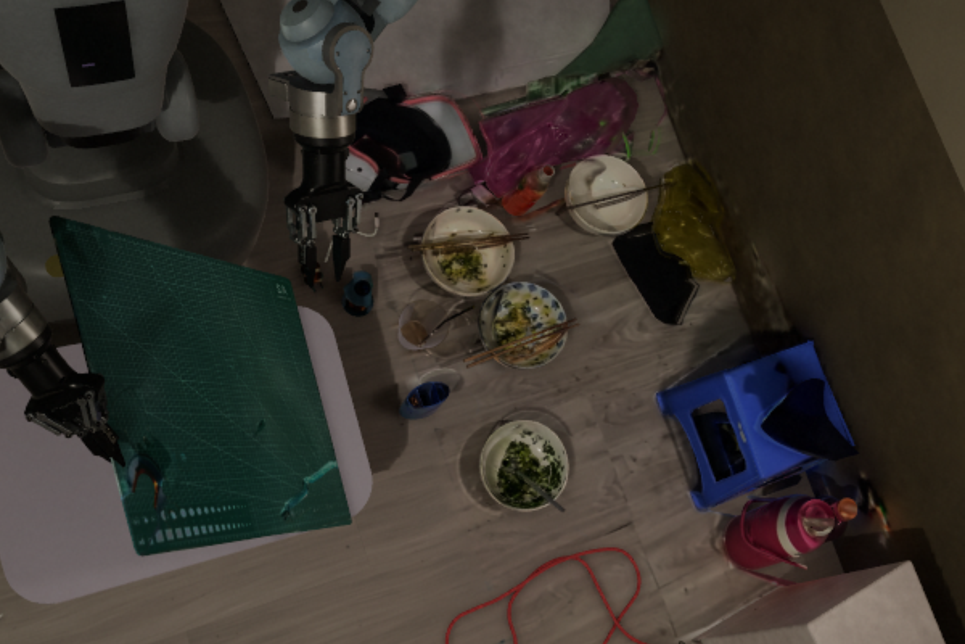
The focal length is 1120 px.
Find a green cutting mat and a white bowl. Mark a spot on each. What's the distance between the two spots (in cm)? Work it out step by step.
Green cutting mat: pixel (184, 401), depth ≈ 149.8 cm
White bowl: pixel (555, 451), depth ≈ 229.3 cm
Gap across the image ≈ 49.3 cm
Depth gap = 229.3 - 149.8 = 79.5 cm
Distance = sqrt(gap across the image^2 + depth gap^2) = sqrt(49.3^2 + 79.5^2) = 93.5 cm
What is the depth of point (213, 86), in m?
2.052
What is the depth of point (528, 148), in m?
2.423
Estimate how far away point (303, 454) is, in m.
1.774
